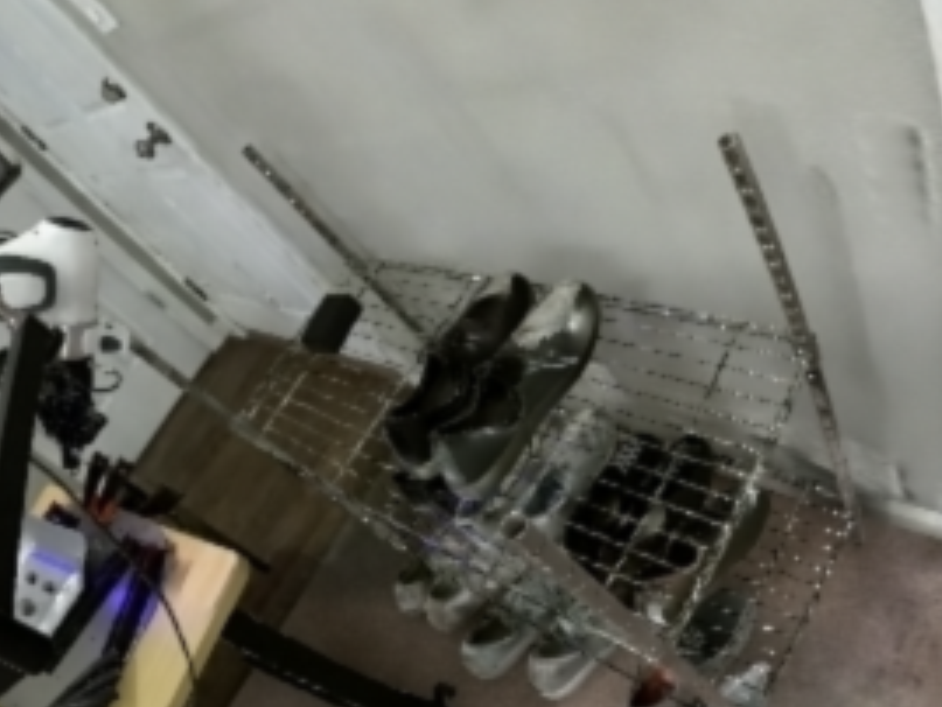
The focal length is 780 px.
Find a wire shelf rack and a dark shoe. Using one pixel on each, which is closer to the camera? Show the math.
Wire shelf rack: pixel (586, 596), depth ≈ 58.8 cm
Dark shoe: pixel (495, 446), depth ≈ 91.7 cm
Comparison: 58.8 < 91.7
Closer: wire shelf rack
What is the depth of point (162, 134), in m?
1.54
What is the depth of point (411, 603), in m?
1.59
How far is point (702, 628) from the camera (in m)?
1.17
